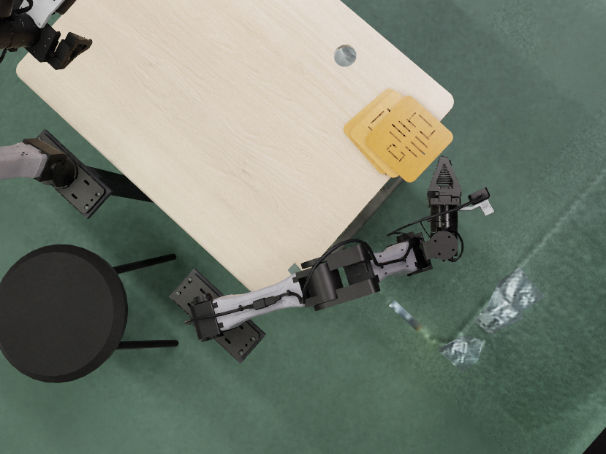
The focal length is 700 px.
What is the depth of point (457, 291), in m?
2.119
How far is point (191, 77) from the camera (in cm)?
154.7
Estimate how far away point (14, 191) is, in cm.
224.6
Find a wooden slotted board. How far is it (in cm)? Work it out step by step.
Pixel: (408, 105)
Endpoints: (386, 163), (431, 114)
Apparent size = √((431 - 386)² + (163 - 114)²) = 67 px
Actual size ≈ 14.2 cm
Distance = focal length · actual size / apparent size = 700 · 14.2 / 67 = 148.4 cm
